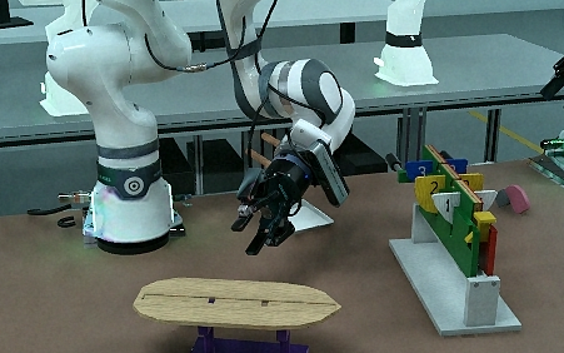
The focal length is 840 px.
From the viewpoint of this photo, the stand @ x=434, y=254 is 1.53 m away.
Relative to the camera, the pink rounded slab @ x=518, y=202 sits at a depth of 1.73 m.
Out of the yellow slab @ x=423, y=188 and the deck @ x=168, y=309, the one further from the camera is the yellow slab.
